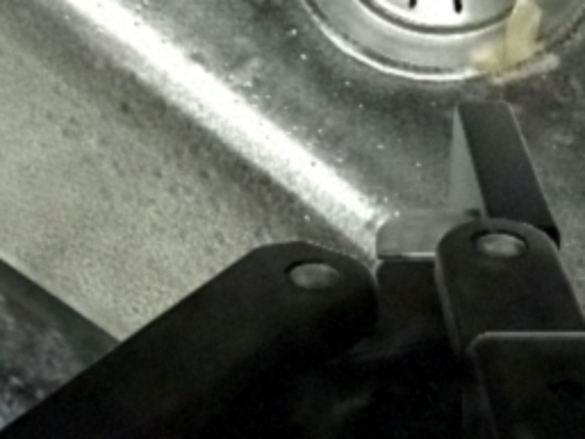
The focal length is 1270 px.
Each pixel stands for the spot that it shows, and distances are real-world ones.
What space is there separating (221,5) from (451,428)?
0.381 metres

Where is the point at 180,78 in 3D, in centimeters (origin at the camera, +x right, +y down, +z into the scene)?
(-4.4, -5.6, 50.4)

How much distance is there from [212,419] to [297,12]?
400mm

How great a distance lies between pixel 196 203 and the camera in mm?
496

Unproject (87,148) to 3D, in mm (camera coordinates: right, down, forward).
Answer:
(-76, -26, 470)

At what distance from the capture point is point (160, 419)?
0.326ft

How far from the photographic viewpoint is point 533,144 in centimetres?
51.6

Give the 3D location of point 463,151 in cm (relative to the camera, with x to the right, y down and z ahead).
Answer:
(2.1, -0.8, 15.6)

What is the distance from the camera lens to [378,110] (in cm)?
51.3

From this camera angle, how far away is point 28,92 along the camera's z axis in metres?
0.464

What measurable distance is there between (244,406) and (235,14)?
396mm

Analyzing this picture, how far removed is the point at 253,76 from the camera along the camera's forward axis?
50.8 centimetres

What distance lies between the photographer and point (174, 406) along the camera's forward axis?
10.1 cm

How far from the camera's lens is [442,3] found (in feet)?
1.629

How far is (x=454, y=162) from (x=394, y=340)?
2.01 inches

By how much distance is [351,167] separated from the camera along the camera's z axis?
1.739ft
